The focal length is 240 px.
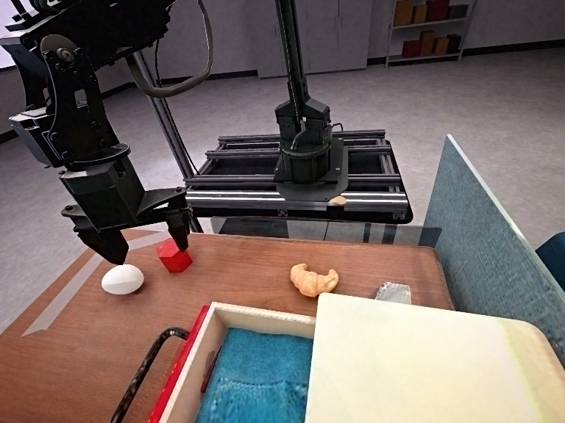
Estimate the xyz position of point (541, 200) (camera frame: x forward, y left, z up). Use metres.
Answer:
(1.332, -1.410, 0.062)

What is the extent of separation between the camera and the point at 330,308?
0.665 feet

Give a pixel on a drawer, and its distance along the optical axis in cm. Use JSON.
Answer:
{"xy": [213, 318], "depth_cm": 23.2}

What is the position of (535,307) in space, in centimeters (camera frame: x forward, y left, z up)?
(18.8, -19.5, -7.4)

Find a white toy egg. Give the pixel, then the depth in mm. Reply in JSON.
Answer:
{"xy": [123, 281], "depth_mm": 341}

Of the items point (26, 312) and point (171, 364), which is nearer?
point (171, 364)

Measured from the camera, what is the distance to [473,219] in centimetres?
28.2

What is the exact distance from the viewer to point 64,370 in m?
0.293

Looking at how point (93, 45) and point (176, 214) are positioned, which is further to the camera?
point (176, 214)

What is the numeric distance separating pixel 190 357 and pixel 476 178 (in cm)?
34.2

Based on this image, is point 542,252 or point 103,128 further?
point 542,252

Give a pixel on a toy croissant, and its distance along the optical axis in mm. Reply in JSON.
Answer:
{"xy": [322, 284], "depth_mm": 316}

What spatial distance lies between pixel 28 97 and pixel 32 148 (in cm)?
3.5

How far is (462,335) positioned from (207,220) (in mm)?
1500

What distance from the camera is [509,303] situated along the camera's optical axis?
0.718 ft

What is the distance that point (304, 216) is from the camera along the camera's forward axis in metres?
0.510

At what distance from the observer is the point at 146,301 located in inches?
13.88

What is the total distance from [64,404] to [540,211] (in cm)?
187.9

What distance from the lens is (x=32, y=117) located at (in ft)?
0.481

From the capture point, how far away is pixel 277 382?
0.207 metres
